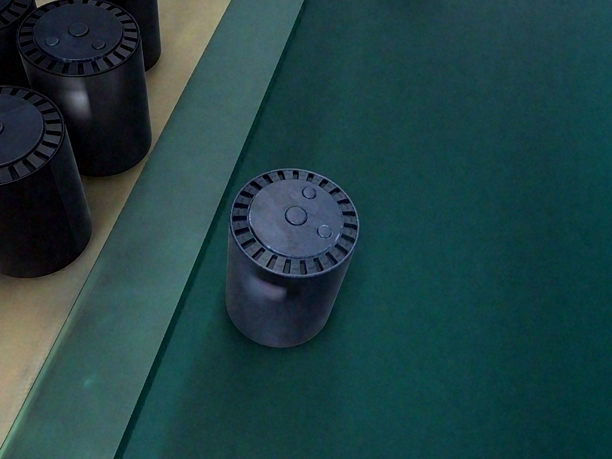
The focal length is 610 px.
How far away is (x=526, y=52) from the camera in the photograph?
1.657 feet

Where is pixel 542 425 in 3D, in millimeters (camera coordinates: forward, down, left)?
(330, 106, -128)

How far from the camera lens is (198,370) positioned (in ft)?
1.053

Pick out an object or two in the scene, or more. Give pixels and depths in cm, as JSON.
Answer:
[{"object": "black cylinder", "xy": [273, 306], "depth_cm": 29.1}]

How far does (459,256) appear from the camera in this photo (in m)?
0.383

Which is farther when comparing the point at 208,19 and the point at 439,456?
the point at 208,19

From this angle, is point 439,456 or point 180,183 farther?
point 180,183

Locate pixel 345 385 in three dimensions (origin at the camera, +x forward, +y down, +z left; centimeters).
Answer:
(32.7, 8.3, -2.1)

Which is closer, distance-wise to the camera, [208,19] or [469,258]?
[469,258]

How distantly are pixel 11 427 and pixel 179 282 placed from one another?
0.105 meters

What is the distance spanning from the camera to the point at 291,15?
1.556 ft

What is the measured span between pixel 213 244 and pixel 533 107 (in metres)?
0.273

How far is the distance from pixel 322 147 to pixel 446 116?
0.335 feet

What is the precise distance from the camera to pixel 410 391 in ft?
1.083

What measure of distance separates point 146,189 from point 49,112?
9.0 cm

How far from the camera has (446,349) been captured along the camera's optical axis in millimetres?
347

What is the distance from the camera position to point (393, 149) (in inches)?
16.76

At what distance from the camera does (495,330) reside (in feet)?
1.173
